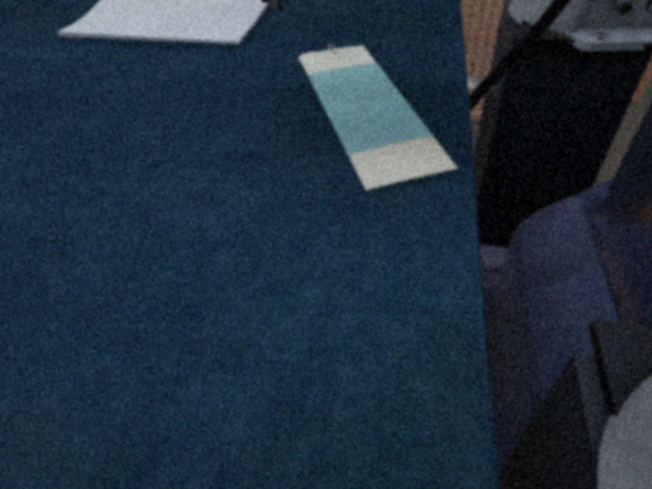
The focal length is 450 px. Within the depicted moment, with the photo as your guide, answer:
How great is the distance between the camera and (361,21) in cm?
48.8

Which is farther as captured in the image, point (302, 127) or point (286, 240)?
point (302, 127)

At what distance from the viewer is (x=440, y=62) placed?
41.4 cm

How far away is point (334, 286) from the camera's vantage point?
0.253 m

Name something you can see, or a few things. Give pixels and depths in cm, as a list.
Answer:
- open notebook [197,14]: 51.2 cm
- green cream strip [382,156]: 31.9 cm

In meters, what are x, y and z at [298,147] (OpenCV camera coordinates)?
(-0.021, -0.076, 0.339)

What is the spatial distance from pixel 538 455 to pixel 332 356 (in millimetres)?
141

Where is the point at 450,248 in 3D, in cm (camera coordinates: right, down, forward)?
(7.5, 0.1, 26.4)

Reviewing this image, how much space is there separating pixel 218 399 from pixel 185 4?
0.495 metres

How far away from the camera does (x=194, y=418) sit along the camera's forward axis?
214 millimetres

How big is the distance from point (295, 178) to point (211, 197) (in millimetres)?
58

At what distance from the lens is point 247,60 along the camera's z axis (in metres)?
0.439

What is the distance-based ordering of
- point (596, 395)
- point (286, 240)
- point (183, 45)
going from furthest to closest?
point (183, 45), point (286, 240), point (596, 395)

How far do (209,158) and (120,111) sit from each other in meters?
0.115

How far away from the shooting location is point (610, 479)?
176 mm

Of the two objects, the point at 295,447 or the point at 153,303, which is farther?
the point at 153,303

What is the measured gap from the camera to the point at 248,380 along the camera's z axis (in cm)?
22.3

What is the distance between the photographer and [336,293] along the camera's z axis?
25.0cm
